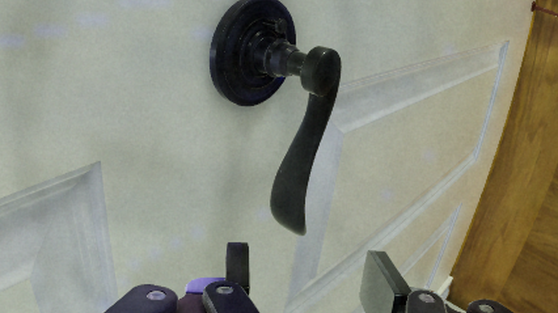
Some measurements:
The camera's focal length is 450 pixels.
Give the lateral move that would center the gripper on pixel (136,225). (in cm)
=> Left 8.2 cm.
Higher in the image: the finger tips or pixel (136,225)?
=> Pixel (136,225).
